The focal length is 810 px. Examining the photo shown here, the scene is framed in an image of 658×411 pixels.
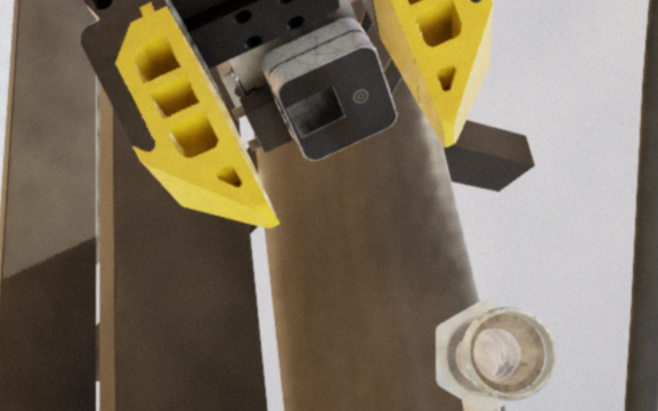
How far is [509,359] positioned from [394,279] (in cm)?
40.0

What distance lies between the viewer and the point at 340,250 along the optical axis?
2.144ft

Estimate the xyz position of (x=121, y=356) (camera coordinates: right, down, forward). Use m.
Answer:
(-0.272, 0.198, 1.066)

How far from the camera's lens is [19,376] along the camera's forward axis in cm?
175.6

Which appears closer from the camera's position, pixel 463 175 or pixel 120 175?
pixel 463 175

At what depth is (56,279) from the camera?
6.253 ft

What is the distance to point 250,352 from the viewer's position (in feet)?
3.845

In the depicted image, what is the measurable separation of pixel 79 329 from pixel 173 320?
2.749 feet

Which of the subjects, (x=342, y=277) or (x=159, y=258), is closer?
(x=342, y=277)

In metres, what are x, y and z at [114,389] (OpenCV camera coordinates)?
(-0.275, 0.237, 1.044)

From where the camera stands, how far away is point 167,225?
1200 millimetres

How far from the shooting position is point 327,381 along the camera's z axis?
0.615 m

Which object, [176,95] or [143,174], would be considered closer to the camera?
[176,95]

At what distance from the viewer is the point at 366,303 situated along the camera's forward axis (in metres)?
0.628

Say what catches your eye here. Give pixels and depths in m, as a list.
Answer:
- off-white ring (535, 388): 0.151 m

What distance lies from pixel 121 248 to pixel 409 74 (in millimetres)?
963

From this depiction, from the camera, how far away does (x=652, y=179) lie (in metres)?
0.370

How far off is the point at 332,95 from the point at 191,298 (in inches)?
34.73
